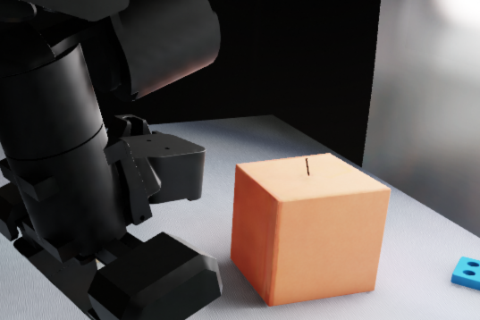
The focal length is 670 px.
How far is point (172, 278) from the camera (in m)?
0.33
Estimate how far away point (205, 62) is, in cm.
37.8
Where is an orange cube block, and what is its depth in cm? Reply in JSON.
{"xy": [281, 214], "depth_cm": 53.2}
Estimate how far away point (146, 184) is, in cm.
38.3
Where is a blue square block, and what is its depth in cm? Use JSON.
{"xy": [462, 276], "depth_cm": 59.6}
